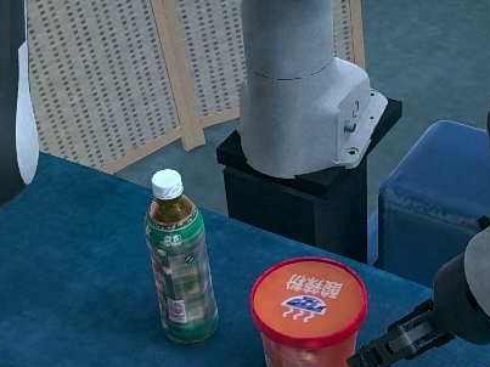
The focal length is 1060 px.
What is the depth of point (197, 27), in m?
2.543
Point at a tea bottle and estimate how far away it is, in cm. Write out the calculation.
Position in the image: (176, 276)
Opposite edges: (153, 271), (208, 263)
Size in pixels = √((208 - 153)² + (271 - 263)²) = 56 px
Real size ≈ 6.0 cm
Depth = focal length · real size / size in pixels = 1060 · 6.0 / 56 = 113.6 cm
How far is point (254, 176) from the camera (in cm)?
140.2
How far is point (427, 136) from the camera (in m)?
1.392
